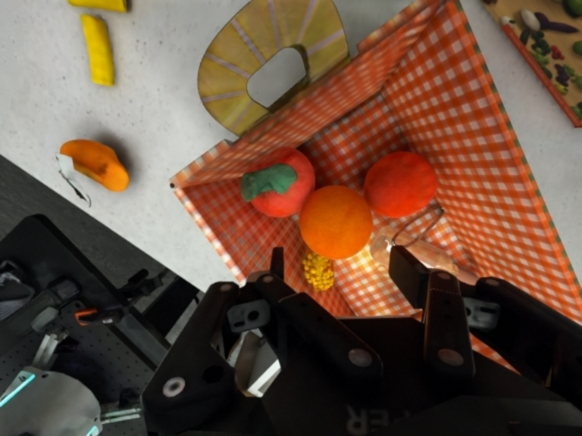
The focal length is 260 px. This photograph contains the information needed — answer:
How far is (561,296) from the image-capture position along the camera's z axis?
0.559 ft

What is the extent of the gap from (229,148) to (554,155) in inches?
10.86

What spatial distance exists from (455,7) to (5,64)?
37.3 cm

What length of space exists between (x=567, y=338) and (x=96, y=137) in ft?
1.161

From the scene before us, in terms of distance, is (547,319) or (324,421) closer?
(324,421)

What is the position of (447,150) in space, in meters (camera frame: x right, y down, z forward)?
(0.111, -0.048, 0.185)

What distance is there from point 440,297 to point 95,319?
1.824ft

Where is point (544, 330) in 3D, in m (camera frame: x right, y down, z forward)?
(0.088, 0.039, 0.091)

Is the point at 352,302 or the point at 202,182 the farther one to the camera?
the point at 352,302

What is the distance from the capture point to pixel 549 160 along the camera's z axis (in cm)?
22.9

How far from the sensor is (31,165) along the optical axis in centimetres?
27.7

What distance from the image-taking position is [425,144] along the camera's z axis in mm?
204

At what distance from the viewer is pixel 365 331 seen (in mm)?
91

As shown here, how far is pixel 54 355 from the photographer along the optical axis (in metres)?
0.514

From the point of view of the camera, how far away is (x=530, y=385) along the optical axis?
0.071 metres

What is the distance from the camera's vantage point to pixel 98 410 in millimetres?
494

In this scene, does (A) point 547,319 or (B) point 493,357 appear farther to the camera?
(B) point 493,357
